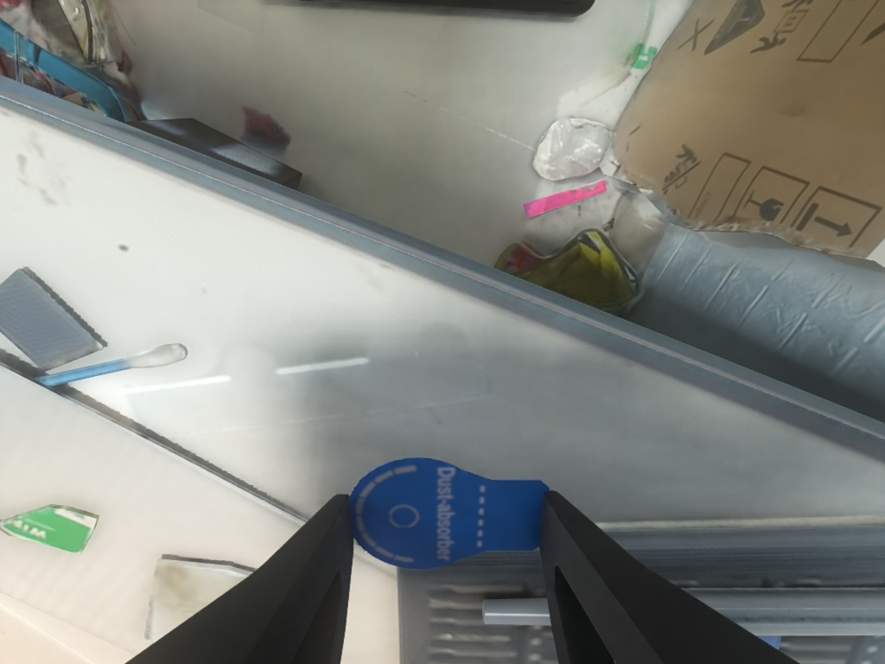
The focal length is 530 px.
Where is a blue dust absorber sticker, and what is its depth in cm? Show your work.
Pixel: (391, 499)
Edges: (349, 500), (540, 536)
Size in pixels = √((540 - 349)² + (536 - 500)²) = 194 px
Physical size ≈ 4.1 cm
Distance = focal length × physical size / size in pixels = 530 × 4.1 / 194 = 11.2 cm
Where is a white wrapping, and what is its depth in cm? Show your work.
Pixel: (569, 138)
Edges: (542, 137), (599, 163)
Size in pixels = √((599 - 542)² + (163 - 137)²) = 63 px
Physical size ≈ 10.6 cm
Distance = focal length × physical size / size in pixels = 530 × 10.6 / 63 = 89.2 cm
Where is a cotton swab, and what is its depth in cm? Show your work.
Pixel: (145, 357)
Edges: (47, 385), (187, 349)
Size in pixels = √((187 - 47)² + (385 - 349)²) = 145 px
Physical size ≈ 3.9 cm
Distance = focal length × physical size / size in pixels = 530 × 3.9 / 145 = 14.3 cm
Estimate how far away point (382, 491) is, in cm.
10.8
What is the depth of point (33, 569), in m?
0.166
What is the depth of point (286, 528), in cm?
16.0
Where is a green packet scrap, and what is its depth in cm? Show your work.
Pixel: (57, 520)
Edges: (15, 514), (91, 534)
Size in pixels = √((91 - 15)² + (534 - 514)²) = 79 px
Physical size ≈ 2.2 cm
Distance = focal length × physical size / size in pixels = 530 × 2.2 / 79 = 14.8 cm
